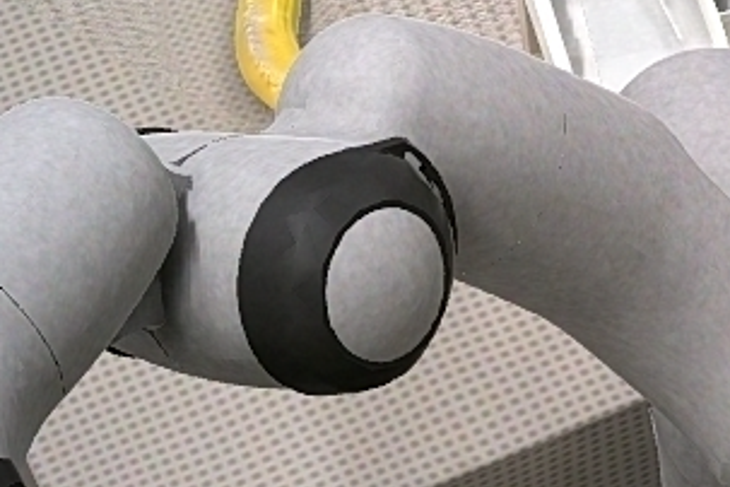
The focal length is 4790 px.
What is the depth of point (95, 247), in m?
2.006
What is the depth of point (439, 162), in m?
2.144
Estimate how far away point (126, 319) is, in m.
2.045
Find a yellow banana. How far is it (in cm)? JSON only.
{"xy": [261, 56], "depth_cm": 284.7}
